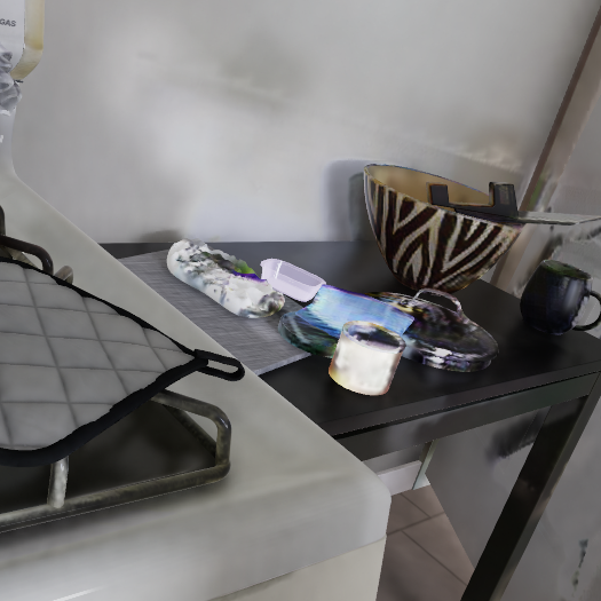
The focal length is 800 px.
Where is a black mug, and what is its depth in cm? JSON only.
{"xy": [556, 282], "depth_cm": 130.7}
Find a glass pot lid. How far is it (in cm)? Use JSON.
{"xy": [450, 346], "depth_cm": 111.1}
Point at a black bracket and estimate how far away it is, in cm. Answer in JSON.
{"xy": [498, 204], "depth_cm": 127.6}
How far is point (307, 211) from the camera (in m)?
1.48
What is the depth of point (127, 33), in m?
1.10
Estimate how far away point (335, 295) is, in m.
1.15
